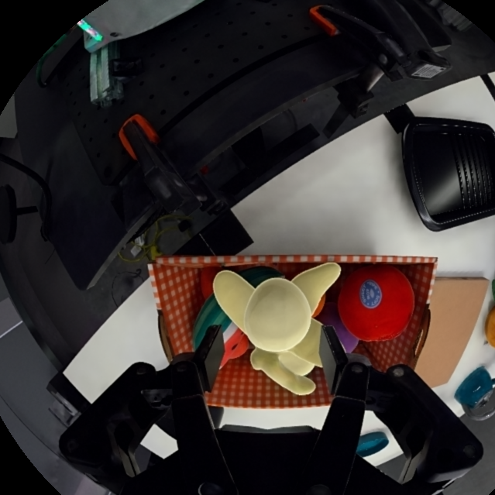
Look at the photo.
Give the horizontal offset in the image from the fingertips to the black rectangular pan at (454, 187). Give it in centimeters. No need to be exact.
It's 27 centimeters to the right.
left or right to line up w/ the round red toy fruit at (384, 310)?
Should be right.
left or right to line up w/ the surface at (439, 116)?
Right for the surface at (439, 116).
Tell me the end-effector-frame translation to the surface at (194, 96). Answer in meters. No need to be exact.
Move the gripper 0.06 meters to the left, 0.18 meters up and 0.05 meters forward.
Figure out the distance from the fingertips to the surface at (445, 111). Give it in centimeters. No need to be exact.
40 centimeters away.
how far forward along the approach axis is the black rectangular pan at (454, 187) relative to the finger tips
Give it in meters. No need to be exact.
Approx. 0.14 meters.
